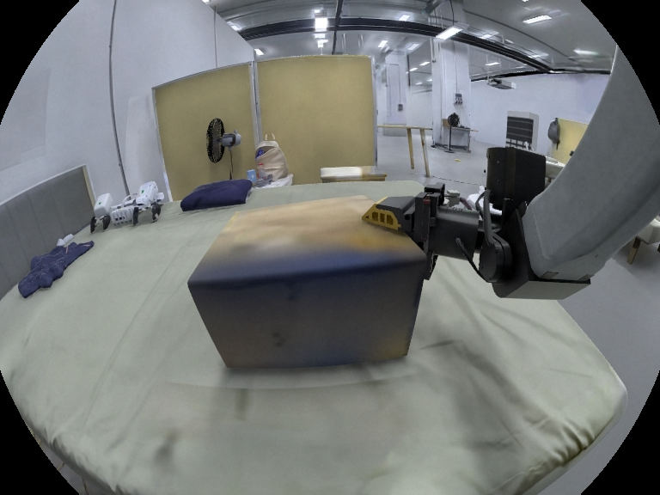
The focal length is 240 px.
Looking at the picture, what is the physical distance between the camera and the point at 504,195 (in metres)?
0.188

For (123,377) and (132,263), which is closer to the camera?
(123,377)

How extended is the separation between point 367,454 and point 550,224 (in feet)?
0.828

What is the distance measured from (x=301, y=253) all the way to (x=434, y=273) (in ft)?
1.047

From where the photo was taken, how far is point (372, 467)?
6.49 inches

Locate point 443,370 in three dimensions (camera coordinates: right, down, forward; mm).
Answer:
(144, 157, 259)

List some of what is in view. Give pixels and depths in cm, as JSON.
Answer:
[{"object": "navy shirt", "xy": [55, 257], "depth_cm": 54.6}, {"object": "folded dark navy garment", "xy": [216, 196], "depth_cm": 90.7}, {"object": "brown container", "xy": [274, 277], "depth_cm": 21.0}]

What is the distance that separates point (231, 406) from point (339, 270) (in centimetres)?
21.3

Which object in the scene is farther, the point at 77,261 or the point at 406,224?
the point at 77,261

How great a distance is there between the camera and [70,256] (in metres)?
0.562

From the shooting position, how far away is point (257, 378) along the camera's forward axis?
0.269 m

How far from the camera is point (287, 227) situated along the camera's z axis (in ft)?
1.006

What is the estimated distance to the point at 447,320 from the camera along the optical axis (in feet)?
1.111

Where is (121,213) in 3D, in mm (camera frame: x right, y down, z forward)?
(-982, -160, 840)

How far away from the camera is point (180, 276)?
1.573 ft

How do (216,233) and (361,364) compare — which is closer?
(361,364)

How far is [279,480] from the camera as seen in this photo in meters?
0.155

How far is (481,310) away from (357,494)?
33.2 cm
